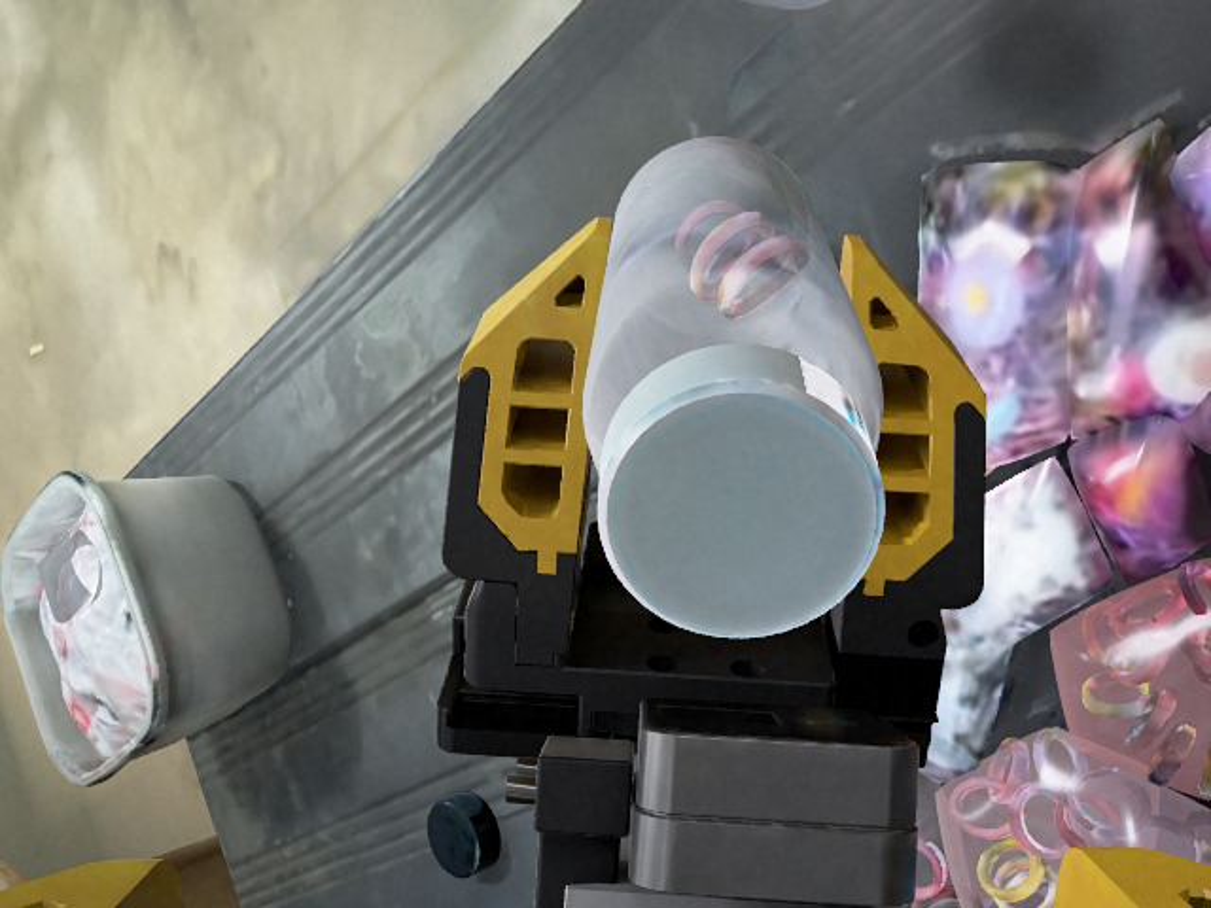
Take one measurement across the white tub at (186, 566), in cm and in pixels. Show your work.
True size: about 13.8 cm
Opposite edges: (102, 480), (187, 736)
Apparent size = sqrt((187 - 102)^2 + (736 - 480)^2) = 270 px
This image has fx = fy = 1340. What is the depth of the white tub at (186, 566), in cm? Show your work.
Depth = focal length * true size / apparent size = 1340 * 13.8 / 270 = 68.5 cm
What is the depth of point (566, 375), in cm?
26.0
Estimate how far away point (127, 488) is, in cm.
66.3
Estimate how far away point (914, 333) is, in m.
0.248
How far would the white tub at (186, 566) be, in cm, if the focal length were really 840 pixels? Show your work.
Depth = focal length * true size / apparent size = 840 * 13.8 / 270 = 42.9 cm
